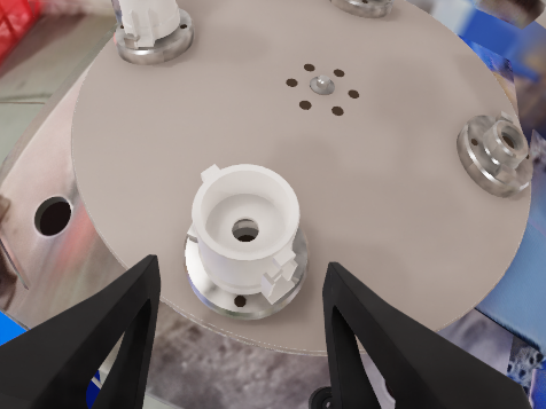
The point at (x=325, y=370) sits 26 cm from the camera.
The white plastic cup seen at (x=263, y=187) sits 13 cm from the camera.
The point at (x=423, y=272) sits 17 cm from the camera.
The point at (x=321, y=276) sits 17 cm from the camera.
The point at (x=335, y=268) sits 11 cm from the camera.
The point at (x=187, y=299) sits 16 cm from the camera.
